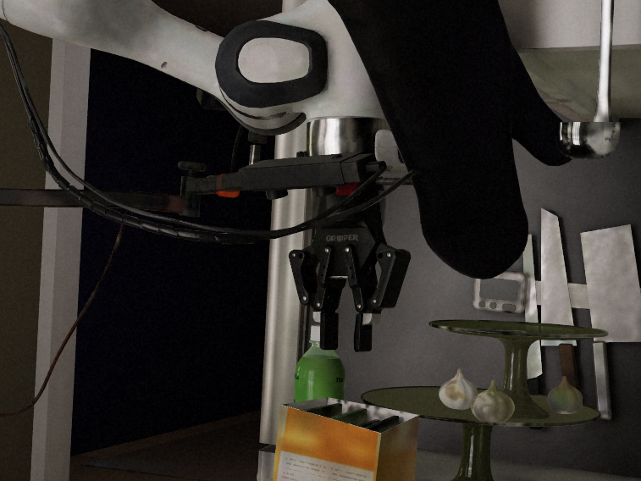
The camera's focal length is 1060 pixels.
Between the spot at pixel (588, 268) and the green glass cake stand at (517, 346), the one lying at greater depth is the spot at pixel (588, 268).
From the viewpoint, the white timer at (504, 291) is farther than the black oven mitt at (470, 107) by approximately 66.3 centimetres.
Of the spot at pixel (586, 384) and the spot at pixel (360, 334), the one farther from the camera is the spot at pixel (586, 384).
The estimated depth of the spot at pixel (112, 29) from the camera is 109.2 centimetres.
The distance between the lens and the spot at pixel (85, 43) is 109.0 centimetres.
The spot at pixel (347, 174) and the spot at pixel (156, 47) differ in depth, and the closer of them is the spot at pixel (347, 174).
